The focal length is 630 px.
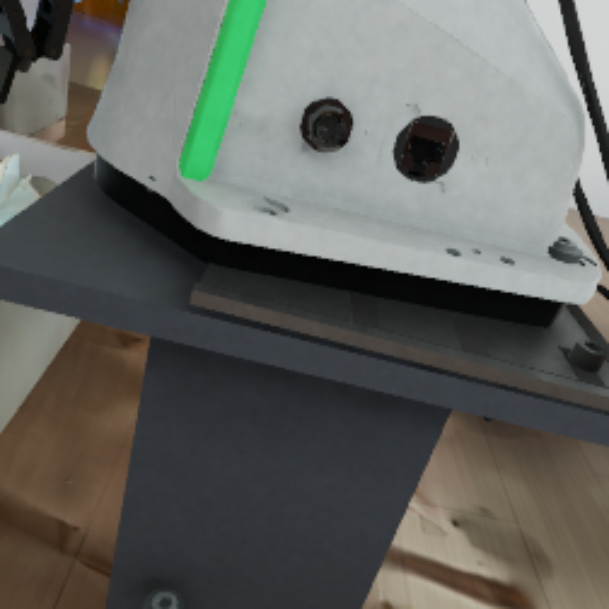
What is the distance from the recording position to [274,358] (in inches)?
8.21

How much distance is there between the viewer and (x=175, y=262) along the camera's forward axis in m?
0.232

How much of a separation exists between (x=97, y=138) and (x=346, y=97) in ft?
0.323

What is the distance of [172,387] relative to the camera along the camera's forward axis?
0.899ft

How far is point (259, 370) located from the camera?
269 millimetres

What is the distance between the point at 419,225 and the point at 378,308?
0.113 feet

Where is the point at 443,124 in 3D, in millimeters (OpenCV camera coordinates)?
(48, -62, 220)

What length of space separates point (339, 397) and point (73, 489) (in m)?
0.424

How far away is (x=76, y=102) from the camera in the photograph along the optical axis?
73.58 inches

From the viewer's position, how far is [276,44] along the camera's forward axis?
20.2 centimetres

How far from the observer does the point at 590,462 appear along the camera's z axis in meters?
0.873

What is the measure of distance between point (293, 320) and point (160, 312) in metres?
0.042

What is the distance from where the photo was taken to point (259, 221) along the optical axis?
7.96 inches

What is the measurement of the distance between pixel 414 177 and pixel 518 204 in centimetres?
4.2

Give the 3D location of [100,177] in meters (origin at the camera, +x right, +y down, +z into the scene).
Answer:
(-0.084, -0.052, 0.263)

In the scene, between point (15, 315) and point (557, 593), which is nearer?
point (15, 315)

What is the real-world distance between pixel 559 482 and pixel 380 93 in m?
0.739

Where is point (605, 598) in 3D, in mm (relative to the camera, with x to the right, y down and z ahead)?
(315, 308, 649)

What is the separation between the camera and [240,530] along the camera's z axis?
0.309 meters
